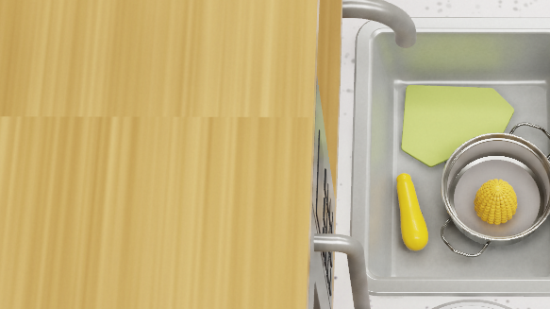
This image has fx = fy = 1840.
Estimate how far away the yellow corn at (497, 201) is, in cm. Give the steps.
True span ~ 3.7 cm
Edges: (473, 201), (516, 201)
Apparent span = 516 - 473 = 43 px
Depth = focal length * true span / apparent span = 1840 * 3.7 / 43 = 158.3 cm
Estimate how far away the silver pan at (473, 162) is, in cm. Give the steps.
True span ~ 9.7 cm
Edges: (498, 132), (498, 246)
Apparent span = 246 - 132 = 114 px
Depth = focal length * true span / apparent span = 1840 * 9.7 / 114 = 156.6 cm
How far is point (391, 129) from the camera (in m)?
1.600
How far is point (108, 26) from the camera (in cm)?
103.5
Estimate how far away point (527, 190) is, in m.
1.574
